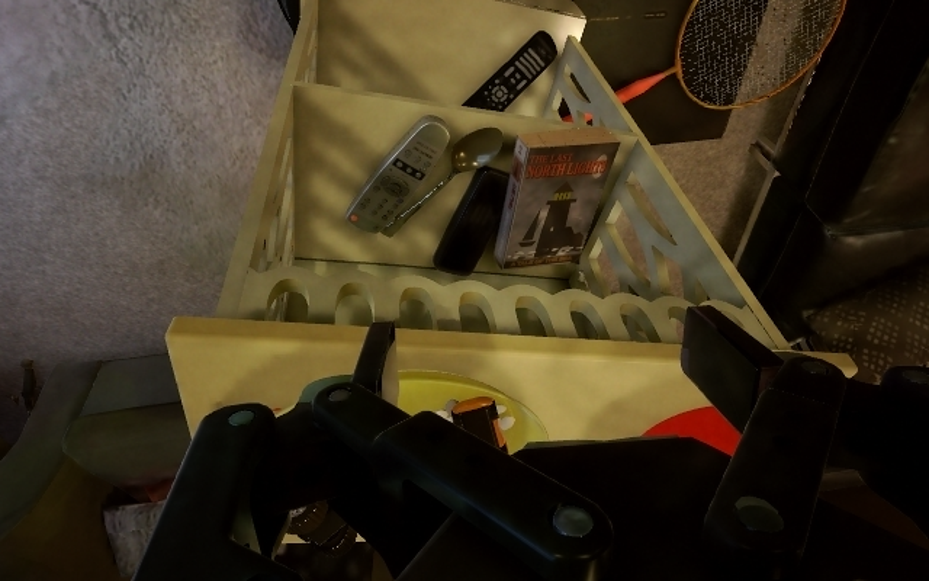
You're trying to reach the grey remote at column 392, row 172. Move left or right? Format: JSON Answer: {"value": "left"}
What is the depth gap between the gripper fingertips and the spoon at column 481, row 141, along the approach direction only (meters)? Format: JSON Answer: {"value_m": 0.436}
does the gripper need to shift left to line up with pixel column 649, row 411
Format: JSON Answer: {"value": false}
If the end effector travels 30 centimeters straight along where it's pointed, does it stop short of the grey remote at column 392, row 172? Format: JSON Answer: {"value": true}
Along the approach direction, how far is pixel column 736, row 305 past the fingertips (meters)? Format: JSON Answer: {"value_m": 0.230}
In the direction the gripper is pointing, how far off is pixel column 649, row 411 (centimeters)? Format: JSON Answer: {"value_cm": 14.3}
